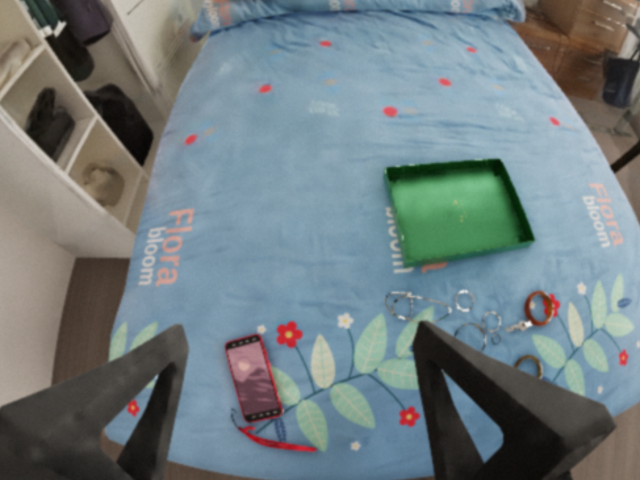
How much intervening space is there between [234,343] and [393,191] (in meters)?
0.458

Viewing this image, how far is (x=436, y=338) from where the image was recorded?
0.094 m

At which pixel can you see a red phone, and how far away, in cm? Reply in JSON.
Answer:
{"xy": [245, 351], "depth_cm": 54.6}

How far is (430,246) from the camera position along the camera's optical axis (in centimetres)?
60.3

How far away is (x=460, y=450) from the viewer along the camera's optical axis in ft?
0.260

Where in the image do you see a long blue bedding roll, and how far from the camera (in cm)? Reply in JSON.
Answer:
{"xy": [218, 9], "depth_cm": 101.5}

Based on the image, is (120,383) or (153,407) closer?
(120,383)

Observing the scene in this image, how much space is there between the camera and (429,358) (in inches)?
3.92

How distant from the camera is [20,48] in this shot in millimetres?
516

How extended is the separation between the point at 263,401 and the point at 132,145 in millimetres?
1412

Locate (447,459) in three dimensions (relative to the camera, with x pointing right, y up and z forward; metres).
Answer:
(0.042, -0.071, 0.077)

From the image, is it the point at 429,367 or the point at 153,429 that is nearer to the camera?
the point at 153,429

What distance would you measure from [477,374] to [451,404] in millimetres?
31

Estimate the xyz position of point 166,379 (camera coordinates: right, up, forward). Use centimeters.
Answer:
(-5.4, -5.0, 9.3)

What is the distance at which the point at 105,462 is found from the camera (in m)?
0.049

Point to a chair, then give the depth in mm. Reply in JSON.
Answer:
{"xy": [632, 155], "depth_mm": 884}

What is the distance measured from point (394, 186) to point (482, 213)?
211 mm

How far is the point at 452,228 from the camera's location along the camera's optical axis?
616 millimetres

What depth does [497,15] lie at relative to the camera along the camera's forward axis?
103.9 centimetres

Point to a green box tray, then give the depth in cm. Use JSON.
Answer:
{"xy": [469, 212], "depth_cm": 62.8}

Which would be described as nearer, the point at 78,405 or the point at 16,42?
the point at 78,405
